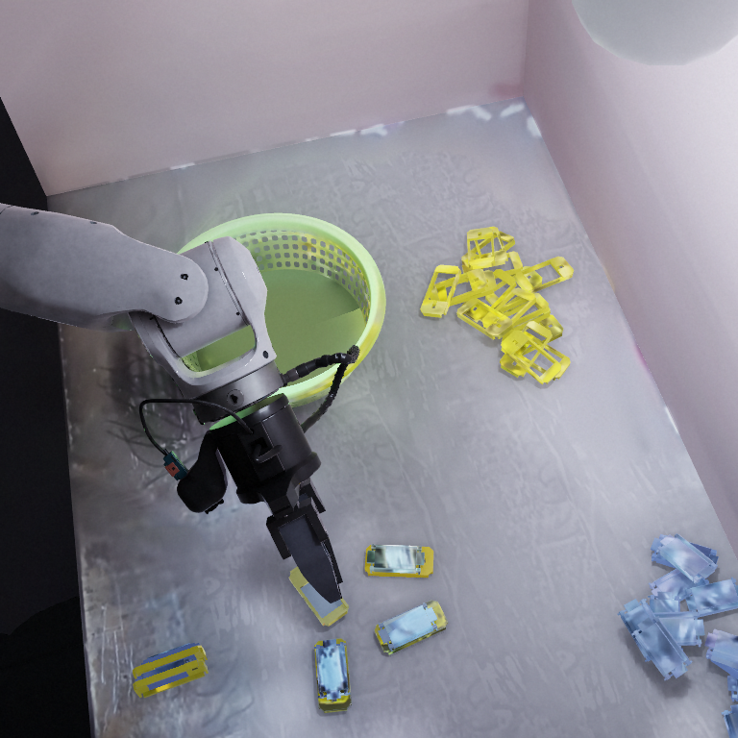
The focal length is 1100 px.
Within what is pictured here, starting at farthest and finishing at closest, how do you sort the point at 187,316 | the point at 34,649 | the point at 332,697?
the point at 34,649
the point at 332,697
the point at 187,316

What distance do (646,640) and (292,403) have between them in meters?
0.41

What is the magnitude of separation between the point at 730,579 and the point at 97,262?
60.0cm

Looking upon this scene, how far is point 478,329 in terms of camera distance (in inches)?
44.01

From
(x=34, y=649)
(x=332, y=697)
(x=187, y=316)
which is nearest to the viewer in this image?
(x=187, y=316)

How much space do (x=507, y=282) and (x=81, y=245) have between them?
484mm

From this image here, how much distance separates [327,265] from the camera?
118.4 centimetres

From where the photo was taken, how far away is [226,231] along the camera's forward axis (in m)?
1.14

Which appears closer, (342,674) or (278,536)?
(278,536)

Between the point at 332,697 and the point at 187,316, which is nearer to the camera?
the point at 187,316

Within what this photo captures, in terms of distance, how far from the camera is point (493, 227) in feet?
3.95

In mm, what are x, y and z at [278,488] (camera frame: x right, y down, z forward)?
(-70, 93, 848)

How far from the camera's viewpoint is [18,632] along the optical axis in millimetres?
1723

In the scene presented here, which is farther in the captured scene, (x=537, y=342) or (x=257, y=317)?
(x=537, y=342)

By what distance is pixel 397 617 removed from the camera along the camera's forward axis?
0.96 m

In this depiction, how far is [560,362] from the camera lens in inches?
43.47

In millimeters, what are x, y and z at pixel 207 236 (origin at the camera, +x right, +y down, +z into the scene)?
(-168, -137, 1138)

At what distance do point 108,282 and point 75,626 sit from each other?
1039 millimetres

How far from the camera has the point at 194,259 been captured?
33.73 inches

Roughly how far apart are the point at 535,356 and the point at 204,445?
1.245 ft

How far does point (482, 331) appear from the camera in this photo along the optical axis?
43.76 inches

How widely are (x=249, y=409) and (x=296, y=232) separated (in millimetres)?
330

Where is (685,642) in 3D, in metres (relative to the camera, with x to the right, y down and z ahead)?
(0.268, 0.231, 0.927)
